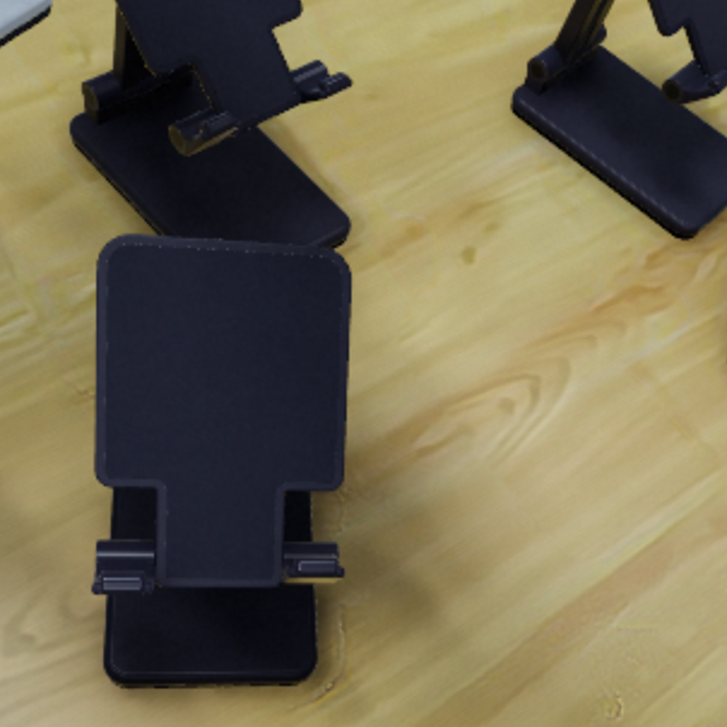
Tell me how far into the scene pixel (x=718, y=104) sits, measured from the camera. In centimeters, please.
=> 58.4
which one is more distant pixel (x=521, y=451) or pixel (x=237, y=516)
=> pixel (x=521, y=451)
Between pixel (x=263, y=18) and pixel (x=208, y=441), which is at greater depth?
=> pixel (x=263, y=18)
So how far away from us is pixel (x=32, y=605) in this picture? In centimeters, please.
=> 38.0
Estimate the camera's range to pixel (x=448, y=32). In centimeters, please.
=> 58.2
